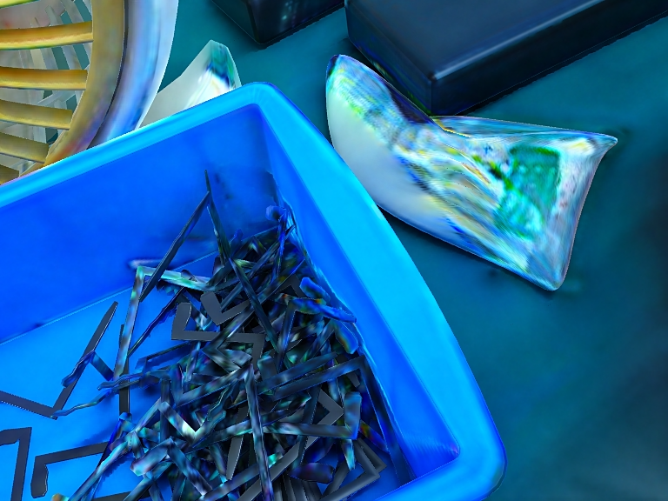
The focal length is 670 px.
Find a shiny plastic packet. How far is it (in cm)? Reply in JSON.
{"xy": [536, 187], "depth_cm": 22.7}
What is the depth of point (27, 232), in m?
0.198
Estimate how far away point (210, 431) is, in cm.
17.9
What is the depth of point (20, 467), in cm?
20.0
